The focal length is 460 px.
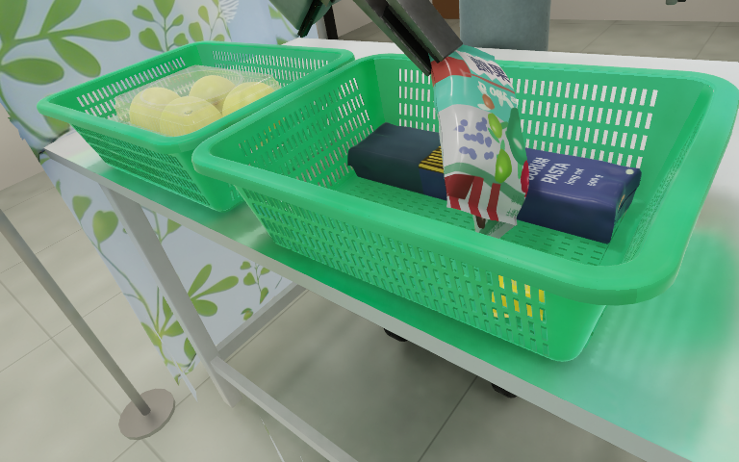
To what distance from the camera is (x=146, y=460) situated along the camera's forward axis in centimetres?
110.0

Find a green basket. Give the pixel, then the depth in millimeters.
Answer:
(374,216), 266 millimeters

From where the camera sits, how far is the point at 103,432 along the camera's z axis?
118.1 cm

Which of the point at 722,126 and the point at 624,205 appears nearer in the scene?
the point at 722,126

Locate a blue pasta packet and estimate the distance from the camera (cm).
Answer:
(578, 196), 35.5 cm

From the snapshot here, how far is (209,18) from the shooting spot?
93.4cm

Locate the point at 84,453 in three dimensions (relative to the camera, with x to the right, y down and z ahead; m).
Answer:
(-0.700, 0.547, 1.140)

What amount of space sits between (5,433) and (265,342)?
2.305 ft

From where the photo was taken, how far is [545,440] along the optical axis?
0.994 m

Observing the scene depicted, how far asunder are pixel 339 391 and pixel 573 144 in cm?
93.0

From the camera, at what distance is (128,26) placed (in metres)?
0.826

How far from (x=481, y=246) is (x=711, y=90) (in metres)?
0.242

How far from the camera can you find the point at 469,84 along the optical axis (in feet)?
1.039

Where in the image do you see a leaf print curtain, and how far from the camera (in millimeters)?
(12, 116), 721 millimeters

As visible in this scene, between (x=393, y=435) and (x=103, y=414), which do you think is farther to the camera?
(x=103, y=414)

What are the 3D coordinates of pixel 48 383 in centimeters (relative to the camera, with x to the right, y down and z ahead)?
(-92.8, 44.1, 134.4)

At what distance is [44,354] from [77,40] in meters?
1.102

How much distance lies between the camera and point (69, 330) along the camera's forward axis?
1515mm

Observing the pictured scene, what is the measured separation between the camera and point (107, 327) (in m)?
1.498
